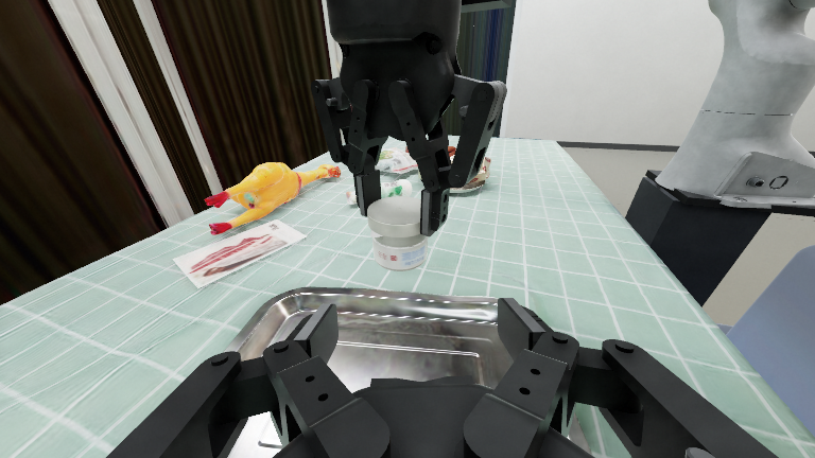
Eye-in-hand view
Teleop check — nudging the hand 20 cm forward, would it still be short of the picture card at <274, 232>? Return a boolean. True
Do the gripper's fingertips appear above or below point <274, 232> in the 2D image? Below.
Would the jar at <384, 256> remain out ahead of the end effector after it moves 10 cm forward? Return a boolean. False
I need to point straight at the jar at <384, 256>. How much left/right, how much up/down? 2.4 cm to the left, then 1.5 cm up.
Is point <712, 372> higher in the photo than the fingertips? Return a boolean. False.
